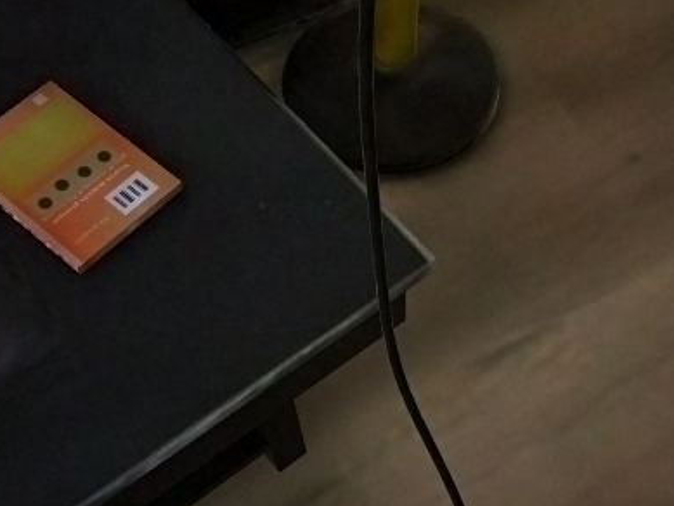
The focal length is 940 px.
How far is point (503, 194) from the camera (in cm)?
141.6
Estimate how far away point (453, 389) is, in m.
1.276
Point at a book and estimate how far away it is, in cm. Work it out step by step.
Location: (47, 149)
Endpoints: (20, 224), (106, 123)
Apparent size = sqrt((106 - 20)**2 + (224 - 123)**2) = 133 px
Real size ~ 13.6 cm
Depth = focal length * real size / apparent size = 940 * 13.6 / 133 = 96.1 cm
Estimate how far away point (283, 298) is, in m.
0.868
